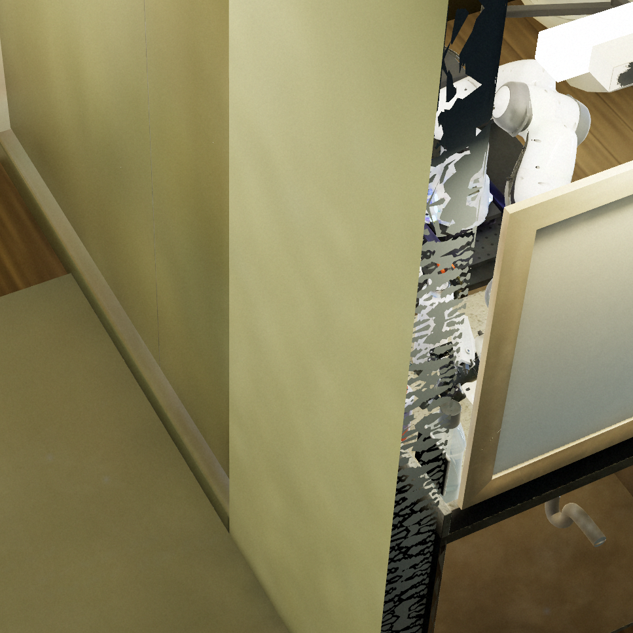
[request] How do point (96, 512) and point (475, 443) compare, which is closer to the camera? Answer in a sentence.
[reply] Pretty sure it's point (475, 443).
[request] How do point (47, 127) and point (298, 167) compare, which is closer to the camera? Answer in a sentence.
[reply] Pretty sure it's point (298, 167).
[request] How do point (541, 146) and point (265, 471) compare, which is closer to the camera? Answer in a sentence.
[reply] Pretty sure it's point (541, 146).
[request] i need the depth for point (385, 563)
Report lengths in metres. Answer in a sentence.
[reply] Point (385, 563) sits about 3.75 meters away.
[request] Estimate the true distance between point (385, 563) and point (96, 512). Report lengths in metres. Answer in a sentence.
[reply] That's roughly 1.26 meters.
